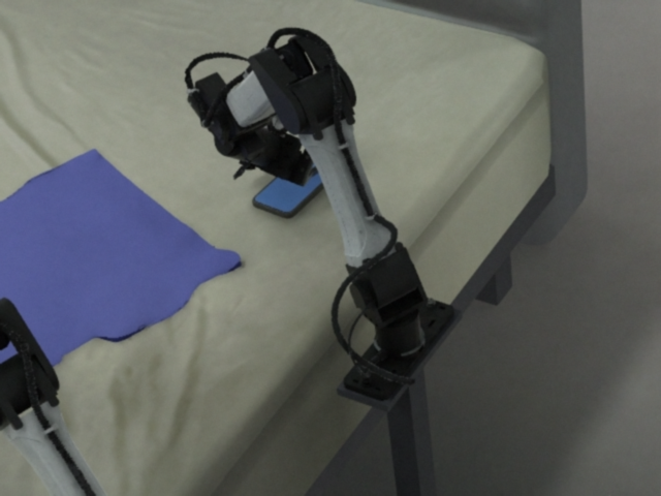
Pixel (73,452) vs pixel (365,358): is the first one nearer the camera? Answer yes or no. yes
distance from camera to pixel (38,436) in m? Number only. 2.21
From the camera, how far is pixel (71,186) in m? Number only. 3.02
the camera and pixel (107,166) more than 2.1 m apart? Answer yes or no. yes
